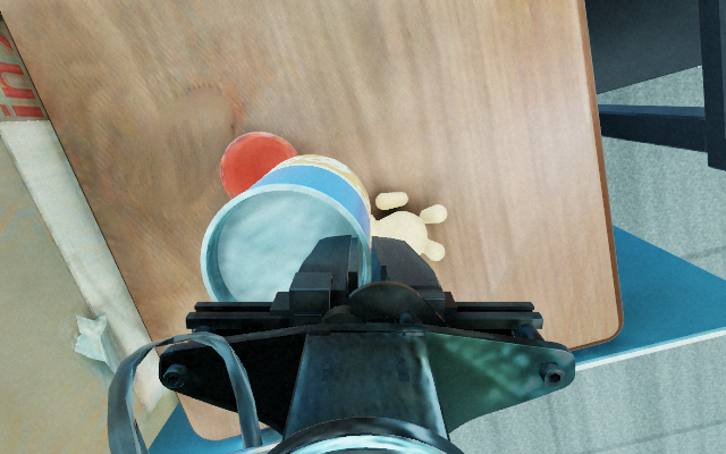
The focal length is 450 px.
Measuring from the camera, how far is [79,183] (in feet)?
0.949

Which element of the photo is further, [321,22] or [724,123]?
[724,123]

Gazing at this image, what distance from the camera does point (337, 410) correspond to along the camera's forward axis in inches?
3.11

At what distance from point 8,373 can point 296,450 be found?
219mm

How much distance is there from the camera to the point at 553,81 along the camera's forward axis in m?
0.276

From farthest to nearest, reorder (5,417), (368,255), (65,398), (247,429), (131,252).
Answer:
(131,252) → (65,398) → (5,417) → (368,255) → (247,429)

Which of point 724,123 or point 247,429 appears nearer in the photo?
point 247,429

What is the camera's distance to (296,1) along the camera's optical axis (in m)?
0.262

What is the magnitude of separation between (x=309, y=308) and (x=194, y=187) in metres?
0.202

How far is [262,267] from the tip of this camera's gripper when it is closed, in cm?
4.1

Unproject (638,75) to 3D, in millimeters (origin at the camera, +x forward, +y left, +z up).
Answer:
(804, -496, 273)

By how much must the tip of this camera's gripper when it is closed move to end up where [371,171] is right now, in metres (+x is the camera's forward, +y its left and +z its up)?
(0.121, -0.005, 0.051)

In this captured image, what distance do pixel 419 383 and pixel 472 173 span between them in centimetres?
22.3

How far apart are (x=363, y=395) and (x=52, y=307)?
23.7cm

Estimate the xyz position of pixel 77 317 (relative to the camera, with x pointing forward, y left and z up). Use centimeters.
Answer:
(25.7, 16.4, -5.2)

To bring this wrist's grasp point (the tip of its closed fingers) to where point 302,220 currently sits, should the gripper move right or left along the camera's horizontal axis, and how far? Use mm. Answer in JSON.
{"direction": "left", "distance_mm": 24}

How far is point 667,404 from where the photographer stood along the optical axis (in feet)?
3.860

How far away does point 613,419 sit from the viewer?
1.187 meters

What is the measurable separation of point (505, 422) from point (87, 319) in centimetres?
116.7

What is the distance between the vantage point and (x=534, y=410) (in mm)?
1175

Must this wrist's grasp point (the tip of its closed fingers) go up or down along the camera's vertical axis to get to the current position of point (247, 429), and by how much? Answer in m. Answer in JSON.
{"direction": "down", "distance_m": 0.019}

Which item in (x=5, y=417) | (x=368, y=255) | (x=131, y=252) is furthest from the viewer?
(x=131, y=252)

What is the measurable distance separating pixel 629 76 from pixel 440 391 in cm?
89.0

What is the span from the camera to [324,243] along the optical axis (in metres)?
0.156

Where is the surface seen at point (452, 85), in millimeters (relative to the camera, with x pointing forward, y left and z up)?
(276, -55, 87)

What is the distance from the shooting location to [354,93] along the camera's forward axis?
0.906 ft

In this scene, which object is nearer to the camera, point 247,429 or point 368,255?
point 247,429
